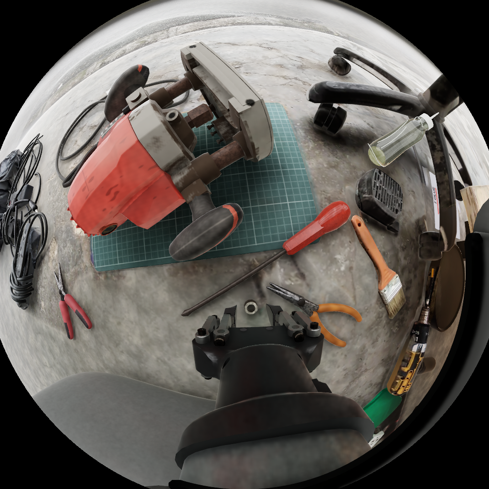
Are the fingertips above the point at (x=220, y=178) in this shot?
No.

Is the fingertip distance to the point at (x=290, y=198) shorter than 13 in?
Yes.

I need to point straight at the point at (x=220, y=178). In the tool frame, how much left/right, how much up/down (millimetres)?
43 mm to the left and 176 mm up.

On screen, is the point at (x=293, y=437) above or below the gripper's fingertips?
Below.

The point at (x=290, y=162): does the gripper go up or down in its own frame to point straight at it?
Up.

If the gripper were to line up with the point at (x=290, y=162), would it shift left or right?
Right.

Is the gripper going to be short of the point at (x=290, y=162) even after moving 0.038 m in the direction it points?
No.

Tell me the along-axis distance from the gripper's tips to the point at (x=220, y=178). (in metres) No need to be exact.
0.02 m.

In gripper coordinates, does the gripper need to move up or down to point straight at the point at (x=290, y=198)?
Up.

